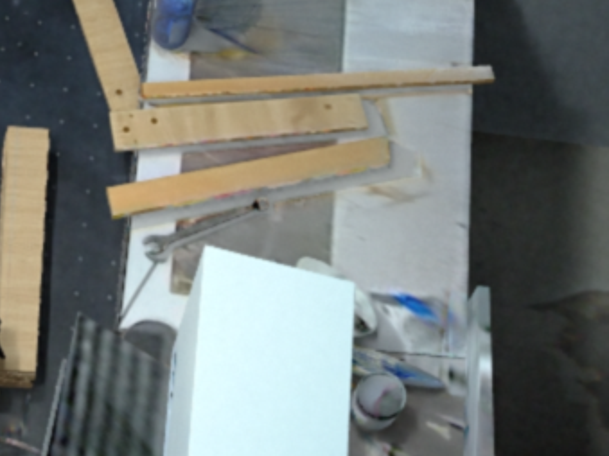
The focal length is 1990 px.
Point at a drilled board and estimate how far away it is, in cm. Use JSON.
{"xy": [257, 119], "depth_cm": 434.6}
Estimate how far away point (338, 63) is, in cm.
444.3
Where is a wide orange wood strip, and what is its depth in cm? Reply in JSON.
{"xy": [236, 184], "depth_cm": 427.3}
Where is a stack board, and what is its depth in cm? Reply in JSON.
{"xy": [18, 225], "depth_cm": 422.5}
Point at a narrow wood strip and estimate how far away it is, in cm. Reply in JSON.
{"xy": [327, 79], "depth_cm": 440.0}
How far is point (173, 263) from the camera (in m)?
4.206
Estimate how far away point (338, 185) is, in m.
4.317
